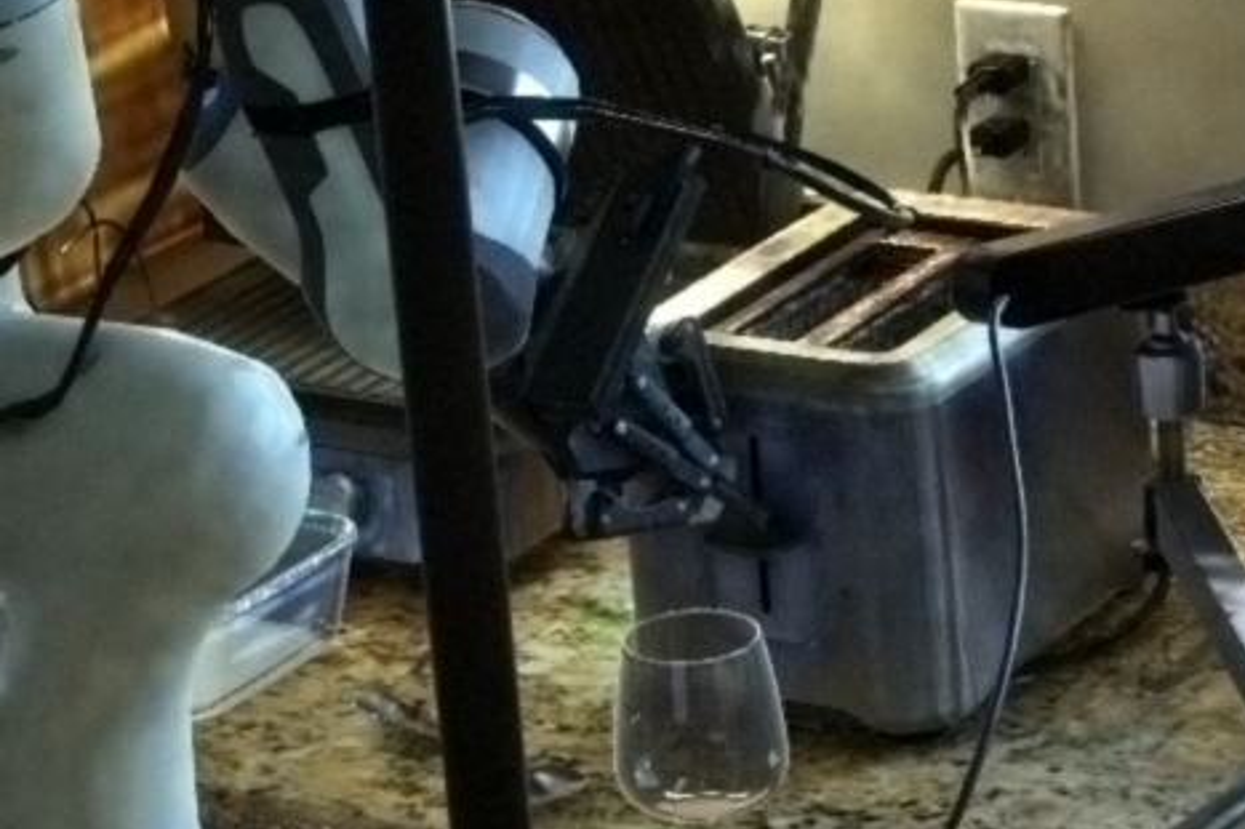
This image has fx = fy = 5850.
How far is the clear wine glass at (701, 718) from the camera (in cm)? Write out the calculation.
Real size ≈ 10.8 cm
Opposite edges: (701, 608), (701, 823)
Apparent size = 823 - 608 = 215 px
Distance = focal length * real size / apparent size = 5850 * 10.8 / 215 = 293.9 cm
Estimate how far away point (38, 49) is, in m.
2.258
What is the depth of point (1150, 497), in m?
2.380
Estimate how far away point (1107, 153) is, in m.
3.226
